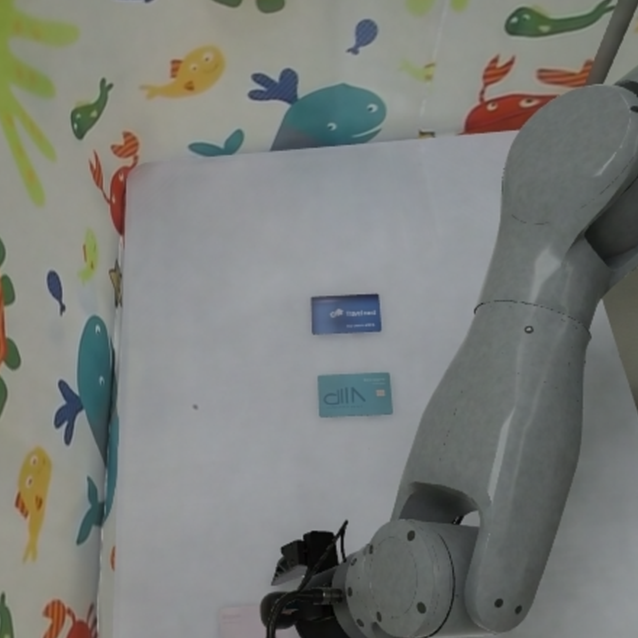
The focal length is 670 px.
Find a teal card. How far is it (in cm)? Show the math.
Position in the image: (337, 392)
Edges: (319, 396), (391, 393)
Span in the image = sqrt((391 - 319)**2 + (396 - 393)**2) = 72 px
Physical span ~ 8.5 cm
Distance from the camera = focal length * physical span / span in the image = 670 * 8.5 / 72 = 79.1 cm
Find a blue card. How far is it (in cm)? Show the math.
Position in the image: (350, 318)
Edges: (311, 315), (379, 312)
Span in the image = sqrt((379 - 311)**2 + (315 - 312)**2) = 68 px
Physical span ~ 8.4 cm
Distance from the camera = focal length * physical span / span in the image = 670 * 8.4 / 68 = 82.8 cm
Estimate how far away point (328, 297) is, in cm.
84.8
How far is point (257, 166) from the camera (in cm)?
94.7
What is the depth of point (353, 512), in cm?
73.7
